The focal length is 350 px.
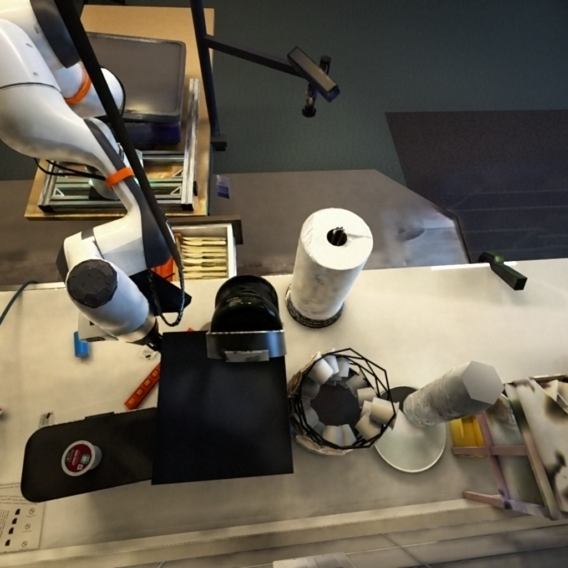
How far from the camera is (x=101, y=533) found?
2.397 ft

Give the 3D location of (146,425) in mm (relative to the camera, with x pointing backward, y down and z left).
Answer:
(-627, 252, 245)

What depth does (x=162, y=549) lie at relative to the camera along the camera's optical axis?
64.4cm

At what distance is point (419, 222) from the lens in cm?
219.3

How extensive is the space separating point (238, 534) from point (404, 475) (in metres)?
0.390

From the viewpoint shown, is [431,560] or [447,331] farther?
[447,331]

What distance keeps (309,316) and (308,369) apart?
26.4 cm

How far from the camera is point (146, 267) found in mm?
611

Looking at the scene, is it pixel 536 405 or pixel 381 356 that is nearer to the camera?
pixel 536 405

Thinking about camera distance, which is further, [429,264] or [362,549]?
[429,264]

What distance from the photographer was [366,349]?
0.932 m

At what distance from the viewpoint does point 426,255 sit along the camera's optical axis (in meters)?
2.091

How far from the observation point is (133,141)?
50.34 inches

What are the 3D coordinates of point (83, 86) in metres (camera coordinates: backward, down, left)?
(-0.831, -0.468, 0.474)

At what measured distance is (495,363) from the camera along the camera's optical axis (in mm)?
935

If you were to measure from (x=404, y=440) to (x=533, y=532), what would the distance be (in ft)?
0.879

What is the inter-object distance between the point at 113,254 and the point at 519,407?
29.18 inches
